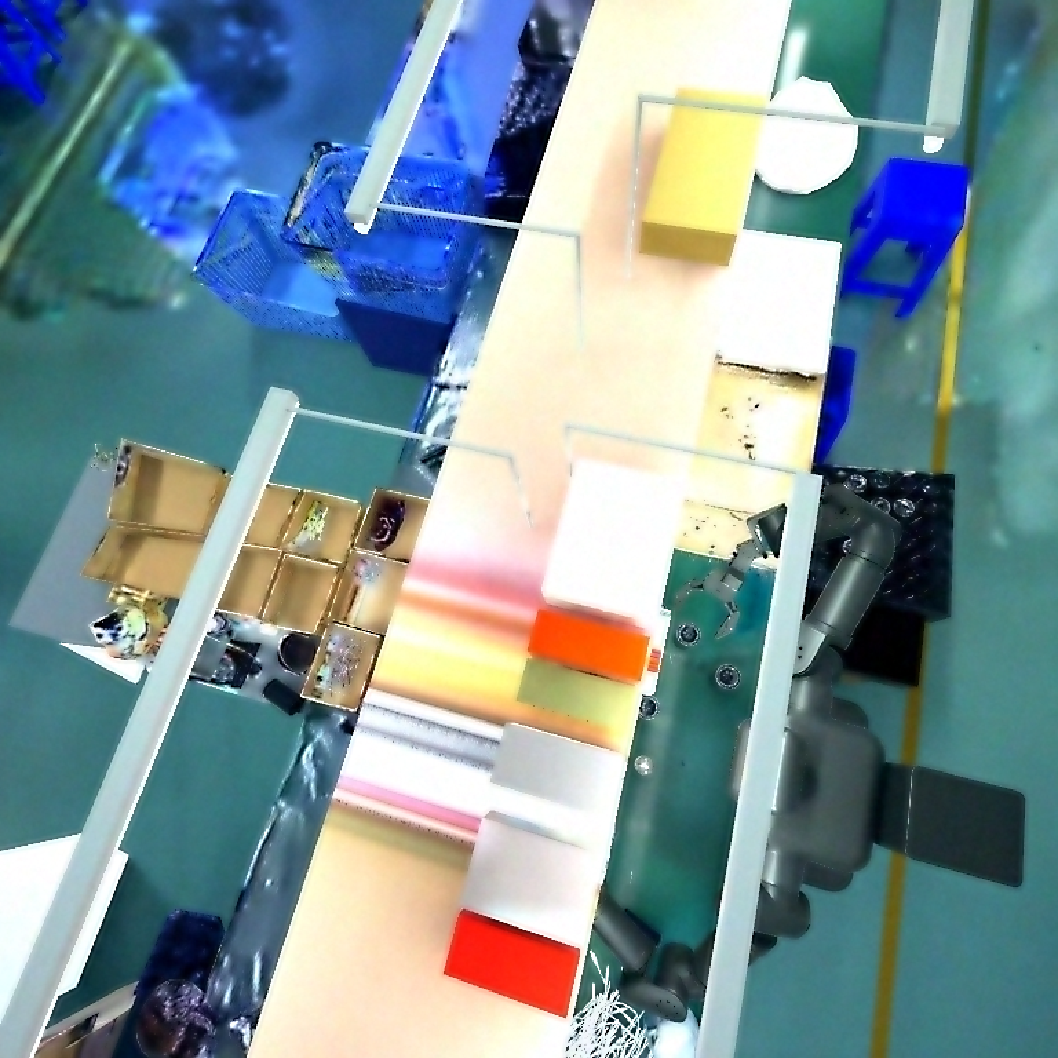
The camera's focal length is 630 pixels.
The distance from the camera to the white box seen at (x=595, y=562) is 1.16 m.
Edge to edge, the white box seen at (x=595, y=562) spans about 0.21 m.
